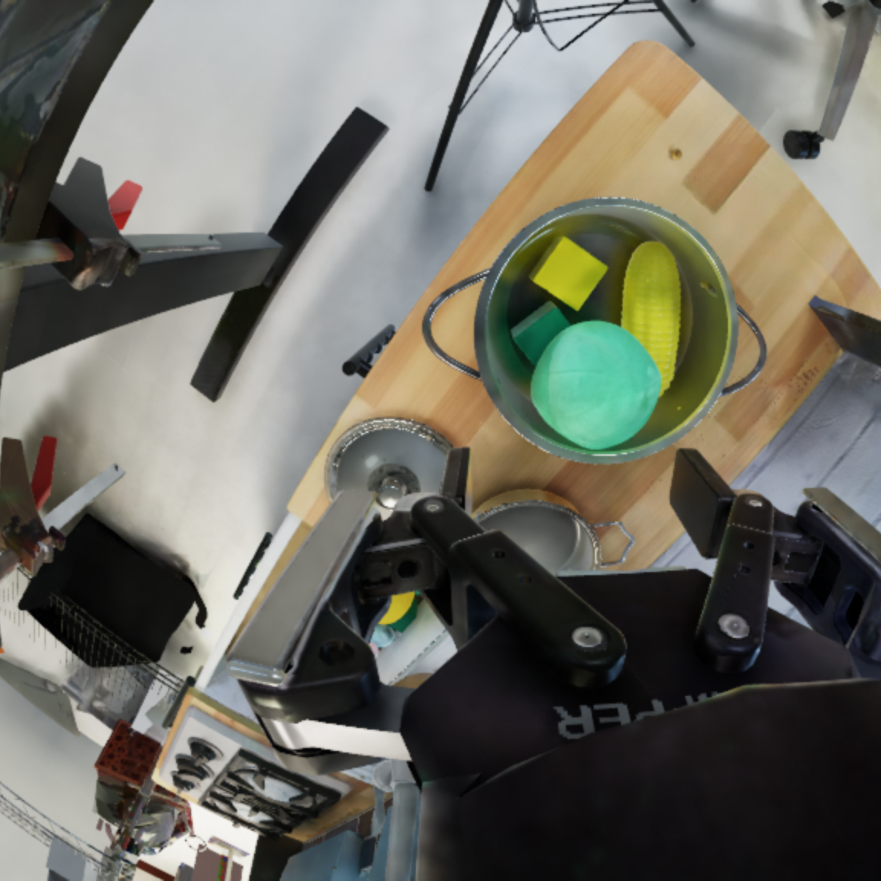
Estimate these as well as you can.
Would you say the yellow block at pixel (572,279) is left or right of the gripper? Right.
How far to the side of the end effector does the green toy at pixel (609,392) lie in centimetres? Right: 2.5 cm.
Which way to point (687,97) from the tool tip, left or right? Right.
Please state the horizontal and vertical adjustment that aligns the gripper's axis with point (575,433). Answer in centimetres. Right: 1.1 cm; down: 1.4 cm.
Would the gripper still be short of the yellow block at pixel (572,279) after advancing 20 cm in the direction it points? No.
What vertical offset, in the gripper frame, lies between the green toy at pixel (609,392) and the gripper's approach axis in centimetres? Up: 0.8 cm.
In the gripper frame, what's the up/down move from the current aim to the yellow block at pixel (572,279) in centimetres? Up: 5.5 cm.
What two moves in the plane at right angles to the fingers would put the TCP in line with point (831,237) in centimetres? Right: 20.2 cm; up: 9.8 cm.
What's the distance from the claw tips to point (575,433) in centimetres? Approximately 6.3 cm.
